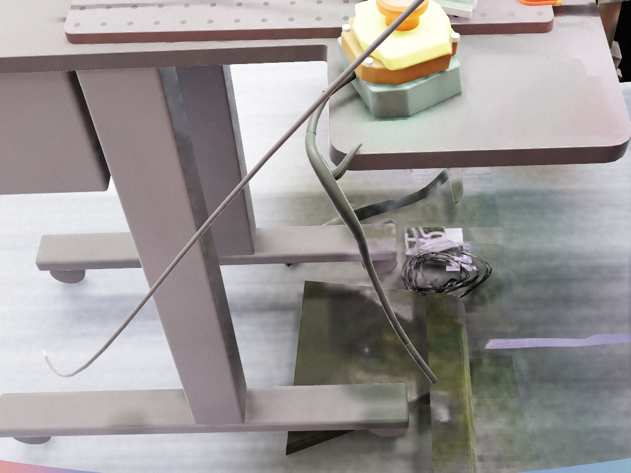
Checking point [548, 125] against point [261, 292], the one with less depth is point [548, 125].
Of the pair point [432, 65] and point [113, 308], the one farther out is point [113, 308].
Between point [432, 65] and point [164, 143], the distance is 0.3m.
